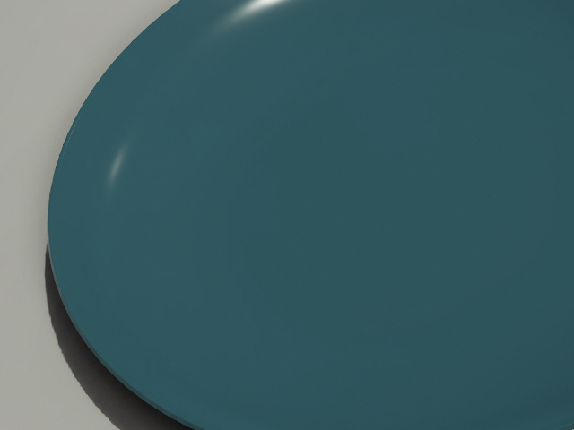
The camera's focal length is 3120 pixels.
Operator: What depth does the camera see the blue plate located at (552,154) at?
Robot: Roughly 0.409 meters
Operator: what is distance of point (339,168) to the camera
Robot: Roughly 0.414 meters
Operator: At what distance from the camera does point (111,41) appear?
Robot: Roughly 0.443 meters
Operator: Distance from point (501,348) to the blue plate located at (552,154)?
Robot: Roughly 0.034 meters
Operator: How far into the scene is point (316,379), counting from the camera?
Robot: Roughly 0.389 meters
